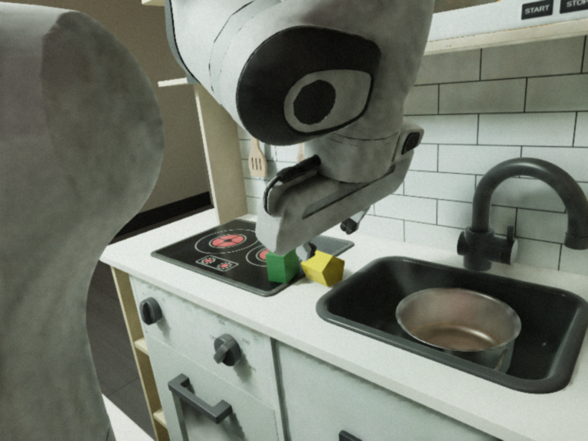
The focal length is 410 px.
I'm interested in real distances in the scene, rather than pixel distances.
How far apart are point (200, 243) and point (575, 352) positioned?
52.3 centimetres

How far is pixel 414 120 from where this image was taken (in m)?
0.546

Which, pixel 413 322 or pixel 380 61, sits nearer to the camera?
pixel 380 61

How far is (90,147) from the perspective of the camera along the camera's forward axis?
15.5cm

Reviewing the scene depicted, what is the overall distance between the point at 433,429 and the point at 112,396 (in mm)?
1103

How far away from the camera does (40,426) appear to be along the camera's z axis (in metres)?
0.211

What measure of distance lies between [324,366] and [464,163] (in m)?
0.305

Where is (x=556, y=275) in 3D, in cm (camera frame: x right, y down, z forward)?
(30.2, 6.3, 47.6)

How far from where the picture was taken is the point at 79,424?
0.234 metres

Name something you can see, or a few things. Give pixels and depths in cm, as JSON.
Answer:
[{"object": "oven knob", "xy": [225, 344], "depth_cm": 49.8}, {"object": "yellow block", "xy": [329, 275], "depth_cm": 50.1}, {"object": "faucet", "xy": [534, 168], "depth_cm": 41.7}, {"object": "wooden slotted spatula", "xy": [259, 164], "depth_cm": 73.7}, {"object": "tap lever", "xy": [507, 246], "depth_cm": 47.7}]

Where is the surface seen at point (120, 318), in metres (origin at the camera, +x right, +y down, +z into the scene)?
(-0.672, 0.378, 1.601)

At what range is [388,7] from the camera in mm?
284

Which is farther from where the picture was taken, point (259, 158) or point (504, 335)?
point (259, 158)

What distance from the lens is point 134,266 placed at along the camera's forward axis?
24.85 inches

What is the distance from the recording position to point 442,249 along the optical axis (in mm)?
576

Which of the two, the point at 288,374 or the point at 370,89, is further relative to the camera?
the point at 288,374

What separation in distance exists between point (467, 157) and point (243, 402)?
1.396 ft

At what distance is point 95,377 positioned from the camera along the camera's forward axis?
0.851ft
